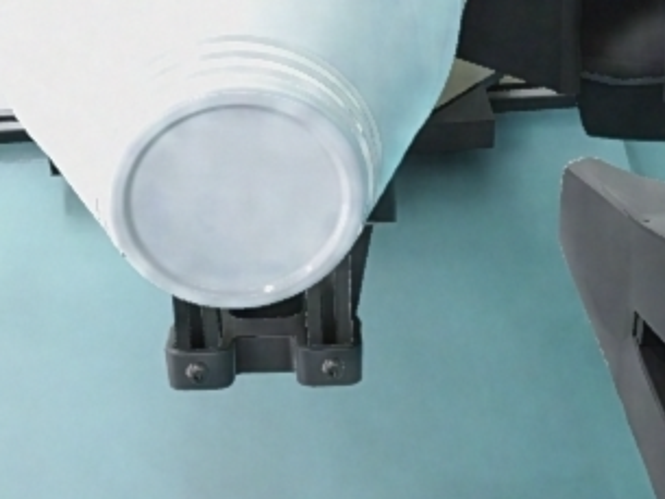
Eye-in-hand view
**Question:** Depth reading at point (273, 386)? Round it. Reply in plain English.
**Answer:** Point (273, 386) has a depth from the camera of 21 inches.

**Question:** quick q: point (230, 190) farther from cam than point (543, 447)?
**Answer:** No.

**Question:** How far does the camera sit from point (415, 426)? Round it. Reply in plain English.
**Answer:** From the look of it, point (415, 426) is 20 inches from the camera.

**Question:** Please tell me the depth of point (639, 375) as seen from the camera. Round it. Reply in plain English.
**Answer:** In this image, the depth of point (639, 375) is roughly 6 inches.

